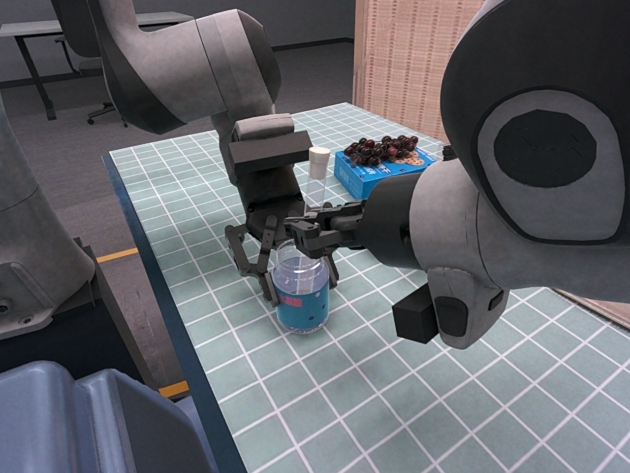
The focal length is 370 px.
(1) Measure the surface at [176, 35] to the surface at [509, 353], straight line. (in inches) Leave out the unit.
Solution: 19.3
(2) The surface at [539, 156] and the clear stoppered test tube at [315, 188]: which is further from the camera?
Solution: clear stoppered test tube at [315, 188]
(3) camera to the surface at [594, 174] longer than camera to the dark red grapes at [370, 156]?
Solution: no
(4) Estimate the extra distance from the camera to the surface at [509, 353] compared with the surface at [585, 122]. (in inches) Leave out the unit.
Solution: 11.7
